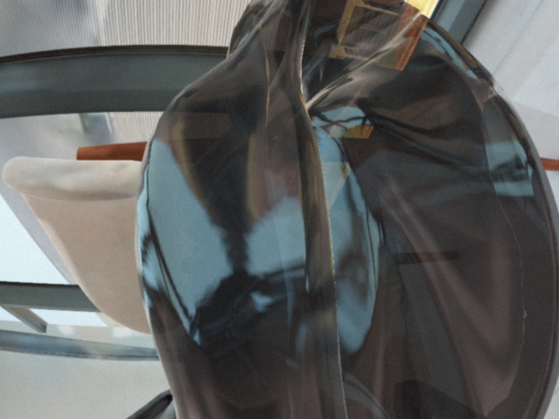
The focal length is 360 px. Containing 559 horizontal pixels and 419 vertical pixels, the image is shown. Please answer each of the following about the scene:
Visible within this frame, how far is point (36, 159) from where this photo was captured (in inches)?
10.28

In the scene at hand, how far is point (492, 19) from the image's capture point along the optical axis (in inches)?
24.45

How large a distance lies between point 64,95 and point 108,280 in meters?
0.427

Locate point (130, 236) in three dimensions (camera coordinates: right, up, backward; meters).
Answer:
(-0.219, -0.037, -0.500)

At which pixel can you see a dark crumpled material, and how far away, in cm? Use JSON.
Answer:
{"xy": [352, 245], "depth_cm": 6.7}

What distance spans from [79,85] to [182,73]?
0.769ft

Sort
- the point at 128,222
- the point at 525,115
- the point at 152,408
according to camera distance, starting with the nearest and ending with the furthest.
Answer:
the point at 152,408, the point at 128,222, the point at 525,115

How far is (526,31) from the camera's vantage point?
53.0cm

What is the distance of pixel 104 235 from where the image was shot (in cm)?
49.4

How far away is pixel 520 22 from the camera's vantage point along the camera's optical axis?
54.3 centimetres

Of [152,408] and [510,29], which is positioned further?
[510,29]

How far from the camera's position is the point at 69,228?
1.574ft

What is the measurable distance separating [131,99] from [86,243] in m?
0.356

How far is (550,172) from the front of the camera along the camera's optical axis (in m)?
0.505

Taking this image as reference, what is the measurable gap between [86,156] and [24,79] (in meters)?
0.565

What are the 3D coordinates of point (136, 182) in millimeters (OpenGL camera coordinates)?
(-111, 22, -265)

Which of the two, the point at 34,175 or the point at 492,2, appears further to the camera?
the point at 492,2

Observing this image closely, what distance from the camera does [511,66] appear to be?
58.6 centimetres
